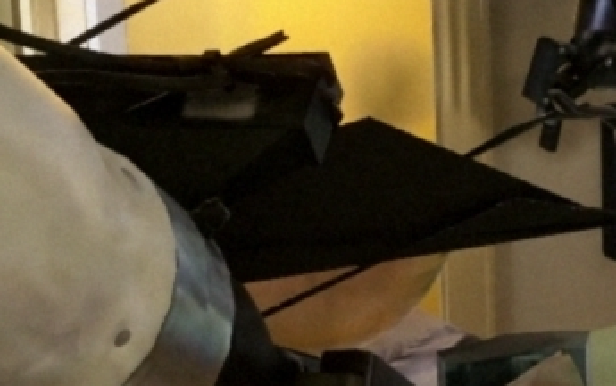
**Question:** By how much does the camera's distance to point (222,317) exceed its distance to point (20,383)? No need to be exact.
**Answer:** About 6 centimeters.

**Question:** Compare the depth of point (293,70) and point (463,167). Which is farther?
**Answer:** Point (463,167), it's more distant.

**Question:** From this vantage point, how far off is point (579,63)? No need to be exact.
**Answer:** I'd say 103 centimeters.

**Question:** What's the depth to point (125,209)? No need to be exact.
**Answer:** Estimated at 31 centimeters.

